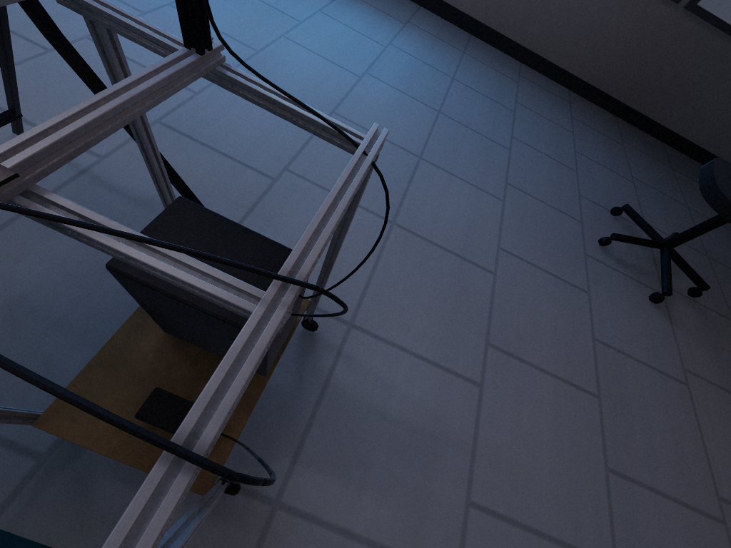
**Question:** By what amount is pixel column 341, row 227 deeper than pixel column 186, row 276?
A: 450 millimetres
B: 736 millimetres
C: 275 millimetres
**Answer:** C: 275 millimetres

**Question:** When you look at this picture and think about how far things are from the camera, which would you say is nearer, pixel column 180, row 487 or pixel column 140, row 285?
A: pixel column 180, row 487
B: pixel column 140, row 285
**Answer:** A: pixel column 180, row 487

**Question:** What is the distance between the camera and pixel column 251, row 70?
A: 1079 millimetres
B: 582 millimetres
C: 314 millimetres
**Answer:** C: 314 millimetres

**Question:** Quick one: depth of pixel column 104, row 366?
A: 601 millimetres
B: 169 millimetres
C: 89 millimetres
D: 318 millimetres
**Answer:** A: 601 millimetres

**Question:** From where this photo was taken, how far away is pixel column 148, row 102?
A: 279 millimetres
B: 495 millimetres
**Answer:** A: 279 millimetres

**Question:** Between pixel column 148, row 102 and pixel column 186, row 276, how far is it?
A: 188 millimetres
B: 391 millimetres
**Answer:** A: 188 millimetres

